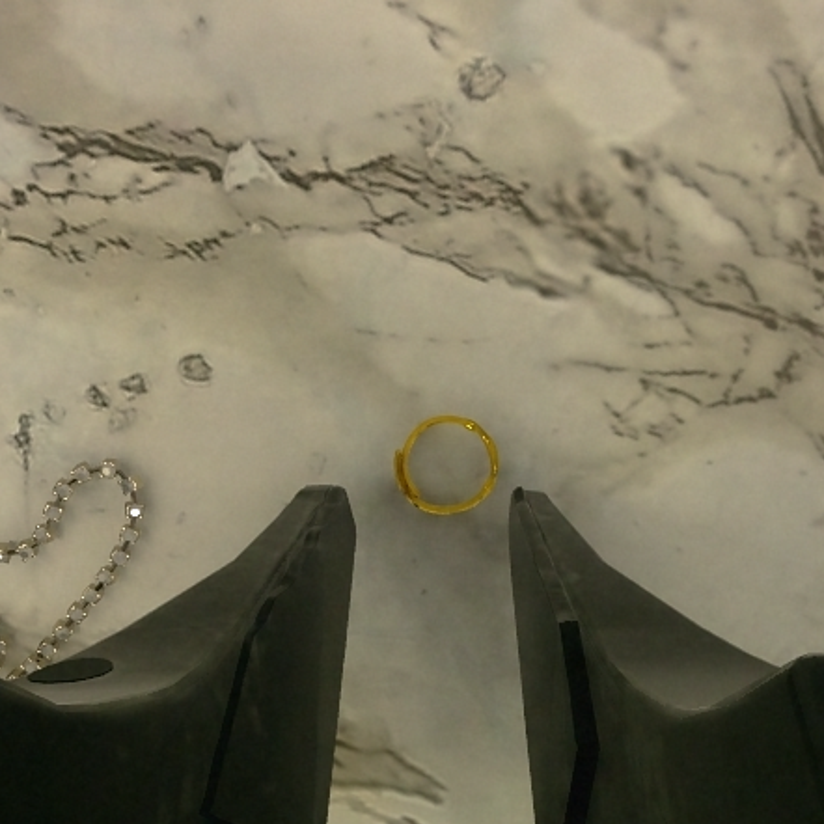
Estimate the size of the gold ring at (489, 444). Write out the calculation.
True size ≈ 2.0 cm
Opposite edges: (408, 499), (484, 432)
Apparent size = √((484 - 408)² + (499 - 432)²) = 101 px
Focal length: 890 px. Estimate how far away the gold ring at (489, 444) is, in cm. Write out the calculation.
Distance = focal length · true size / apparent size = 890 · 2.0 / 101 = 17.6 cm
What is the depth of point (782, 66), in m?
0.152
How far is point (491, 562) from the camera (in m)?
0.175
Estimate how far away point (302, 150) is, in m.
0.155
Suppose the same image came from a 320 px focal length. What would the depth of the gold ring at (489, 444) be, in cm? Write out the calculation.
Distance = focal length · true size / apparent size = 320 · 2.0 / 101 = 6.3 cm
